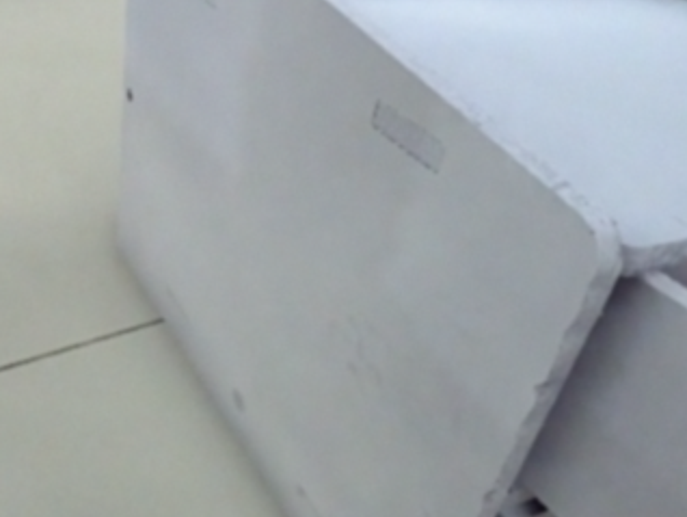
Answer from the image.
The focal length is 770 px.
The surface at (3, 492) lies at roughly 19 cm from the camera.
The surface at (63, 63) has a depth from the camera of 45 cm.
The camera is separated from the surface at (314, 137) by 17 cm.
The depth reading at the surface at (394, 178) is 15 cm.
